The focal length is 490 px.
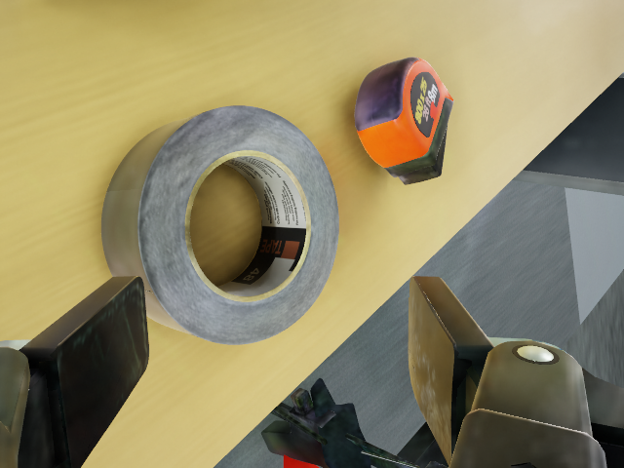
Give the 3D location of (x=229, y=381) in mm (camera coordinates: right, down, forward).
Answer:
(-52, 93, 310)

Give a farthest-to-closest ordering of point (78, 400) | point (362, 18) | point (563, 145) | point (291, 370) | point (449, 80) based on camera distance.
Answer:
point (563, 145), point (449, 80), point (362, 18), point (291, 370), point (78, 400)

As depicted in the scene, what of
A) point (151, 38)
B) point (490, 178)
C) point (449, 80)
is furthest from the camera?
point (490, 178)

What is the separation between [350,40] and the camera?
366mm

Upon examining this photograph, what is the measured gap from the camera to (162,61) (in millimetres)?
271

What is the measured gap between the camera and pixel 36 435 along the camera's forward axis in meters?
0.070

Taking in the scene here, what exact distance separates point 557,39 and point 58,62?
0.576 meters

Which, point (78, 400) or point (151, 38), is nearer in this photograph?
point (78, 400)

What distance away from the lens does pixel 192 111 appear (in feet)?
0.933

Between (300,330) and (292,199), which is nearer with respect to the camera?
(292,199)

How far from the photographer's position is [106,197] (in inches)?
9.87

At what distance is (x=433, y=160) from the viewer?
1.161 ft

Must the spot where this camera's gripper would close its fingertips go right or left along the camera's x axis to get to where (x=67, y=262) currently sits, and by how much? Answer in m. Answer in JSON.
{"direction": "left", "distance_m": 0.114}

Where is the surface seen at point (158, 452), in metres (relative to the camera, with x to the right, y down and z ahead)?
(-0.088, 0.125, 0.281)

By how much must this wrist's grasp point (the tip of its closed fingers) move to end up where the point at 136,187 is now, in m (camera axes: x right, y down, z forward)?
(-0.073, -0.040, 0.109)

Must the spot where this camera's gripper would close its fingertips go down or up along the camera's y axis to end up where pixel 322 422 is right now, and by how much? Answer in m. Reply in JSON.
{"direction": "down", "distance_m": 0.143}

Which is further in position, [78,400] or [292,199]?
[292,199]

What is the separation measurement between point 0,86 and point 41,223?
2.53 inches

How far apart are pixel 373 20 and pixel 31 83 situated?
0.254 meters

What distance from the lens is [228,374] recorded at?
0.309 meters

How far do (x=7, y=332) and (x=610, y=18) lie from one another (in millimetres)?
834

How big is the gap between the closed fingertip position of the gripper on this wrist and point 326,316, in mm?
251

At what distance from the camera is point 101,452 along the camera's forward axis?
0.259 meters

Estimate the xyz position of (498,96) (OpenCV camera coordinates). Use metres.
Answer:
(0.195, -0.144, 0.513)

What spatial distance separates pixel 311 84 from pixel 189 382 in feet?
0.696

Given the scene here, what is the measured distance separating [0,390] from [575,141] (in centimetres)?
113.3

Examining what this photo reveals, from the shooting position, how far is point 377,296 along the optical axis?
40.1cm
